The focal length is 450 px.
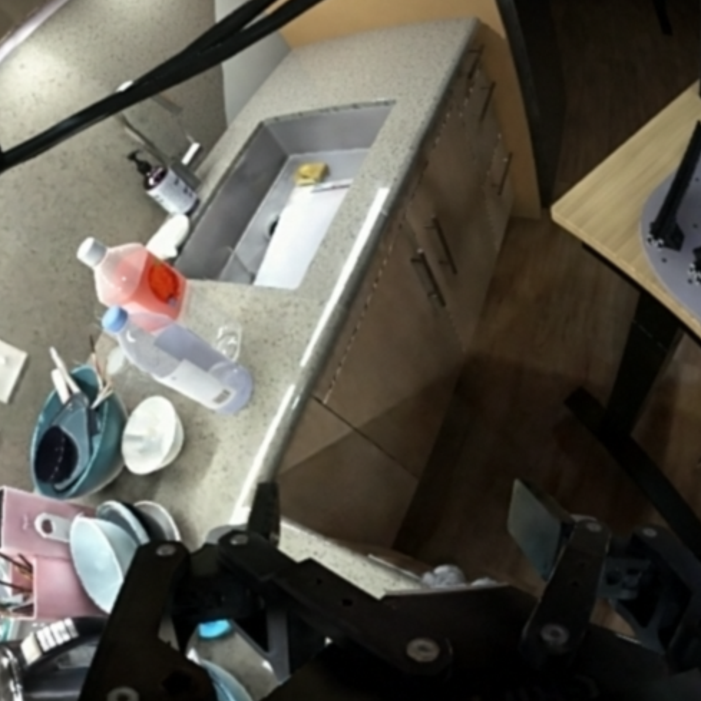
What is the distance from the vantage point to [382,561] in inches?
21.56

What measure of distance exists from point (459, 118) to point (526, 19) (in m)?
0.497

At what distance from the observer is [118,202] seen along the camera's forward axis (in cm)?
94.3

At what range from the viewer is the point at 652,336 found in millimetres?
601

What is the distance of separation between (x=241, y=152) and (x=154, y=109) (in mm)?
260

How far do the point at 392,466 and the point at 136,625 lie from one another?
1030mm

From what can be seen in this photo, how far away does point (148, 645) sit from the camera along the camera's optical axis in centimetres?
6.1

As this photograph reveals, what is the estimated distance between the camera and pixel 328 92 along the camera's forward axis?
1022 mm

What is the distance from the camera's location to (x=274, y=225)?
1.092 metres

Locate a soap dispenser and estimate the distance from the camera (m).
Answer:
(169, 184), 0.925 m

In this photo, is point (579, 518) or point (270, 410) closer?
point (579, 518)

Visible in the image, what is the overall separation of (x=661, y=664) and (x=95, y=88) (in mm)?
1208

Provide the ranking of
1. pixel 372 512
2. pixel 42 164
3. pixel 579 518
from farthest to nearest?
pixel 372 512 > pixel 42 164 > pixel 579 518

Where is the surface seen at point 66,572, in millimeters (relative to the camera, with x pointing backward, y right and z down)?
(-529, -438, 329)

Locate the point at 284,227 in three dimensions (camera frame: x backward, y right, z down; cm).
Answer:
(-106.0, -15.5, -30.3)

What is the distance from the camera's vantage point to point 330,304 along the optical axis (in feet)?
2.257

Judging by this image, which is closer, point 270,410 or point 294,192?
point 270,410

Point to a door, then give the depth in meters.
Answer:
[376,367], 0.881 meters

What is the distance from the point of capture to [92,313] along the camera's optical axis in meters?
0.937
